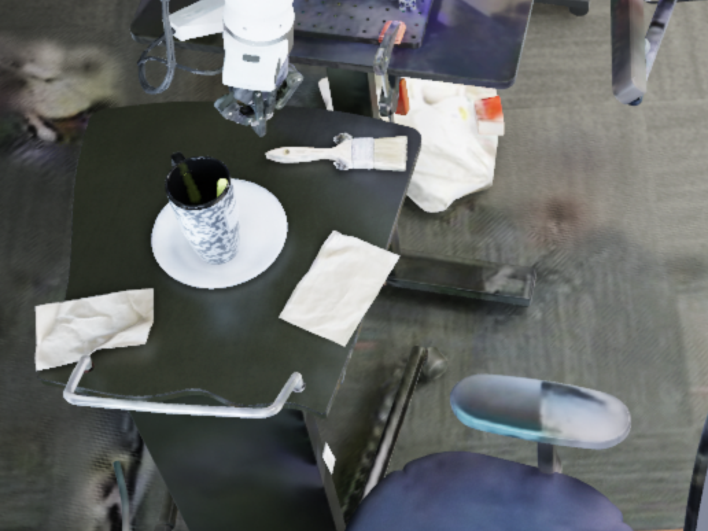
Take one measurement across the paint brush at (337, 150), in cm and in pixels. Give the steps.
Physical size ≈ 19.9 cm
Edges: (271, 149), (405, 153)
Apparent size = sqrt((405 - 271)^2 + (153 - 149)^2) = 134 px
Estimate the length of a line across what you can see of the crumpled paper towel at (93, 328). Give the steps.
Physical size ≈ 15.9 cm
Edges: (35, 338), (153, 318)
Apparent size = sqrt((153 - 35)^2 + (338 - 318)^2) = 120 px
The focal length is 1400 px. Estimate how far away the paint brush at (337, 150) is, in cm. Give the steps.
Depth = focal length * physical size / apparent size = 1400 * 19.9 / 134 = 207.9 cm
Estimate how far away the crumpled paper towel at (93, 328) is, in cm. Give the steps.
Depth = focal length * physical size / apparent size = 1400 * 15.9 / 120 = 185.5 cm
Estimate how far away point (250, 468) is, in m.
2.12
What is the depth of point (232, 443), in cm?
205.6
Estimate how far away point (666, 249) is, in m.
2.84
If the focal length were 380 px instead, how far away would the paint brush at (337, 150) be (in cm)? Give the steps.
Depth = focal length * physical size / apparent size = 380 * 19.9 / 134 = 56.4 cm
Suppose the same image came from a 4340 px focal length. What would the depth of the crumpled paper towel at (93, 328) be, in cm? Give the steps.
Depth = focal length * physical size / apparent size = 4340 * 15.9 / 120 = 575.0 cm
